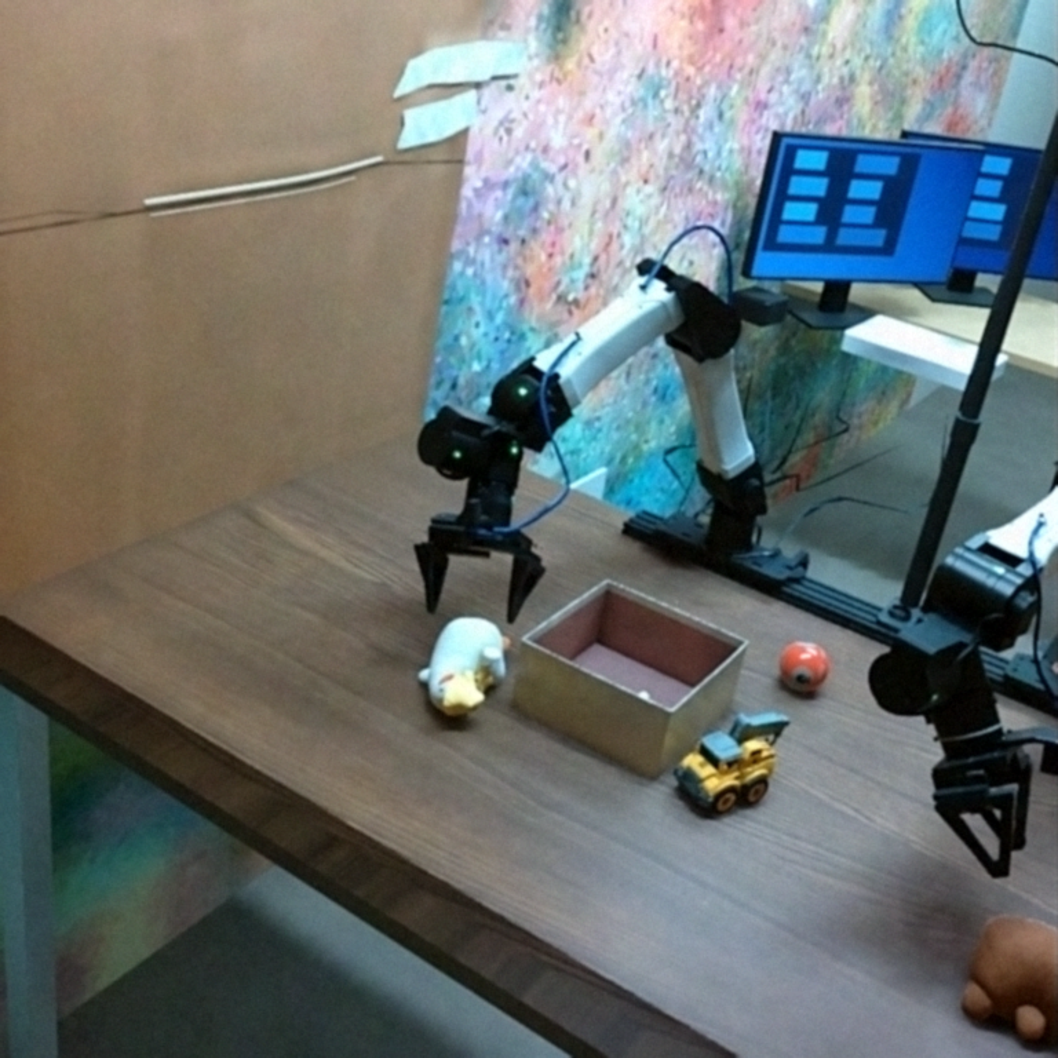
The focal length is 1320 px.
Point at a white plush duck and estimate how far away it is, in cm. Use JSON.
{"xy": [470, 650], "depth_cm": 145.7}
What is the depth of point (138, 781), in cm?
188.3
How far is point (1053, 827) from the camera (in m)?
1.430
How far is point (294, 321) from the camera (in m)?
1.768
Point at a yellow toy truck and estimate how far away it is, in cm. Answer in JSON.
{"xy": [733, 756], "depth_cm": 134.8}
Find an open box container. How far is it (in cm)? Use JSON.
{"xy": [593, 659], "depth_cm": 158.7}
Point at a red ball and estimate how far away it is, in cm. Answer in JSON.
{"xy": [796, 663], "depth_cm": 156.7}
